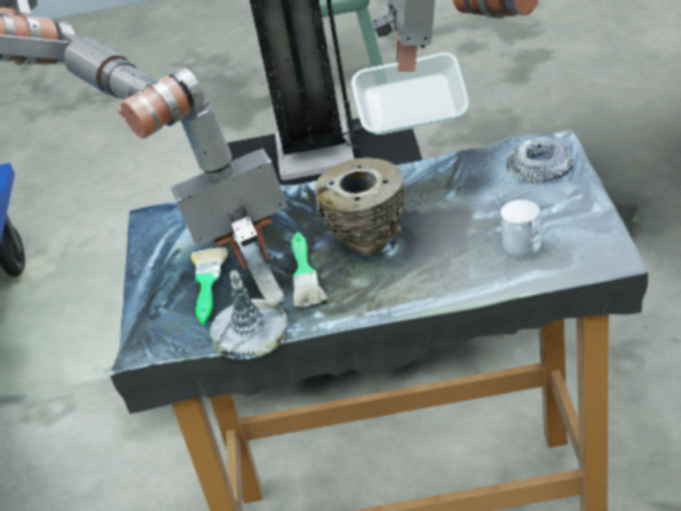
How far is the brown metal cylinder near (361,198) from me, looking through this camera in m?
1.56 m
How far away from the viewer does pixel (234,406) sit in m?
2.02 m
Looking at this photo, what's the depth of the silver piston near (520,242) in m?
1.56 m
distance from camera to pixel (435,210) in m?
1.69 m
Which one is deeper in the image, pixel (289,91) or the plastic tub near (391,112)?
pixel (289,91)
